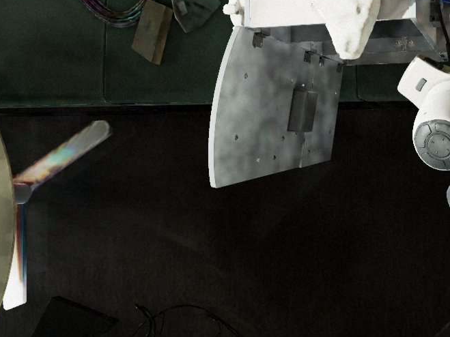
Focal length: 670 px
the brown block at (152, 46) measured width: 0.09 m
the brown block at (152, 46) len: 0.16 m
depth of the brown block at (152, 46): 1.90 m
